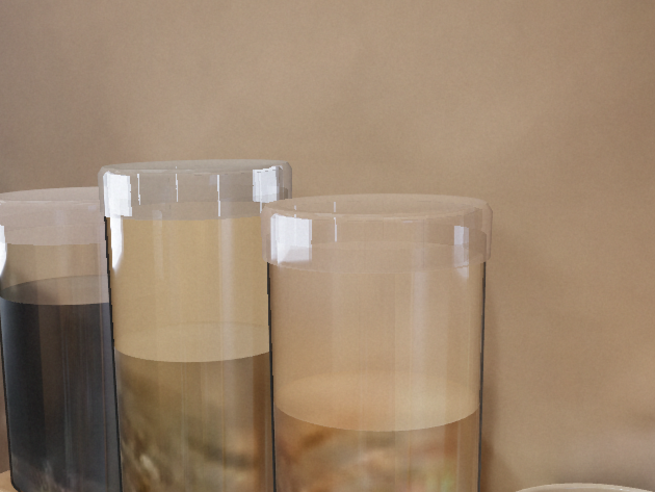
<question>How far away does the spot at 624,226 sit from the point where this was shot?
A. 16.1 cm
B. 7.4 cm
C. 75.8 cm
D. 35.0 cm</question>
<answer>D</answer>
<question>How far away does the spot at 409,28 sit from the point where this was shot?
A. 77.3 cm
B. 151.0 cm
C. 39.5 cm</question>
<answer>C</answer>
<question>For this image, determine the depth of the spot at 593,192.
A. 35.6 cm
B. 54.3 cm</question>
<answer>A</answer>
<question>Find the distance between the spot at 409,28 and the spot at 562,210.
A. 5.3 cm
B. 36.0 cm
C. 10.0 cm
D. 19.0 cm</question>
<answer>C</answer>
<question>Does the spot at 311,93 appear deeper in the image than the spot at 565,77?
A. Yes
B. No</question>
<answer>A</answer>
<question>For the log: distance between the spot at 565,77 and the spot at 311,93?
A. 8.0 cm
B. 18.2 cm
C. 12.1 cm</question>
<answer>C</answer>
